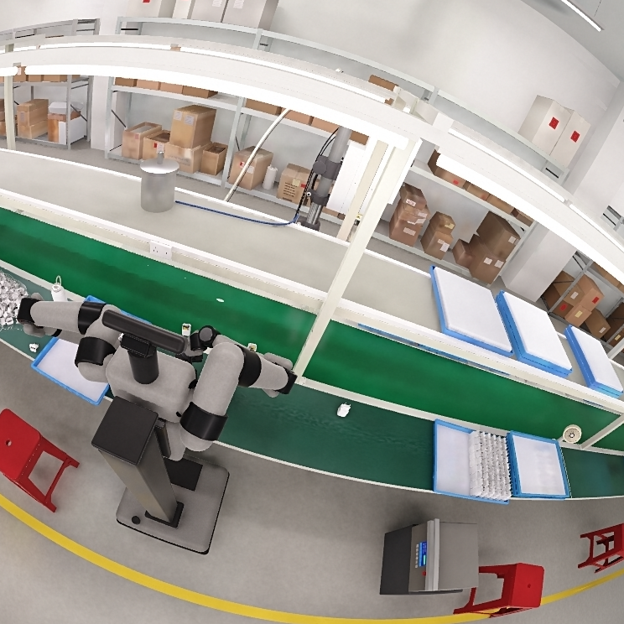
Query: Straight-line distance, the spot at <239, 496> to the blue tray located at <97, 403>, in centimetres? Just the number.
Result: 100.6
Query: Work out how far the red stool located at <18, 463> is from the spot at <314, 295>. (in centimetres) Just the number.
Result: 146.1
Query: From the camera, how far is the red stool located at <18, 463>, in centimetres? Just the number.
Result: 92.1
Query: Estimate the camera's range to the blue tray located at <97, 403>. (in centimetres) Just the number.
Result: 98.2
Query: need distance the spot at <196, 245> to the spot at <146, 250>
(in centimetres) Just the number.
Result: 19.0
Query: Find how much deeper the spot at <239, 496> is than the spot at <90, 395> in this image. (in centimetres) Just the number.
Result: 60.3
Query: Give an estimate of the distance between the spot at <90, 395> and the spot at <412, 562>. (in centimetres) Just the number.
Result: 163.1
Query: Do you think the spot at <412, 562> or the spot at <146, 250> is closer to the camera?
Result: spot at <146, 250>
